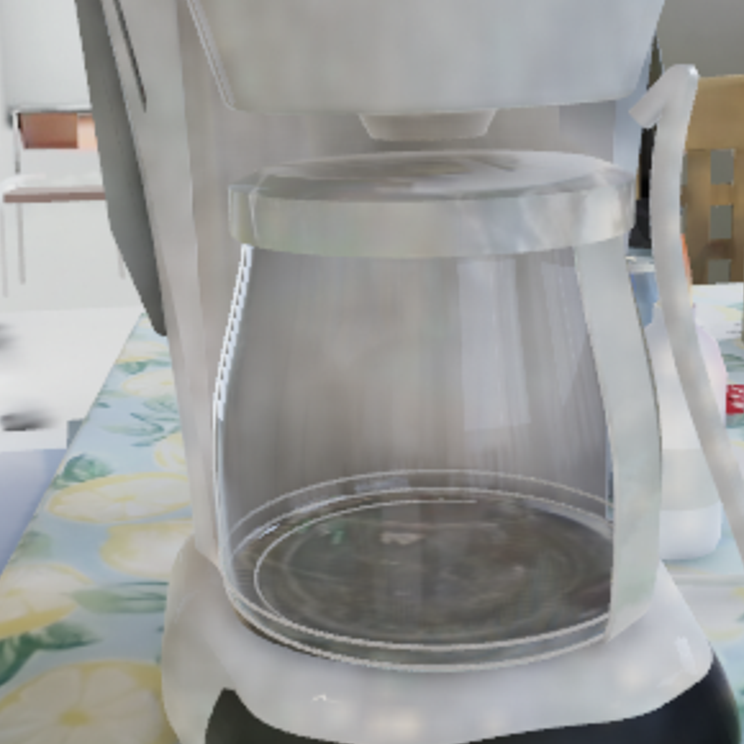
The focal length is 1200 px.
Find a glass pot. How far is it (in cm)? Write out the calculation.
Location: (414, 437)
Endpoints: (437, 151), (437, 672)
Apparent span = 672 - 151 = 521 px
Real span ~ 15.0 cm
Distance from the camera = focal length * real span / apparent span = 1200 * 15.0 / 521 = 34.5 cm
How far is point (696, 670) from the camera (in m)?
0.35
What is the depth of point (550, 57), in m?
0.31
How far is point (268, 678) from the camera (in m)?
0.35
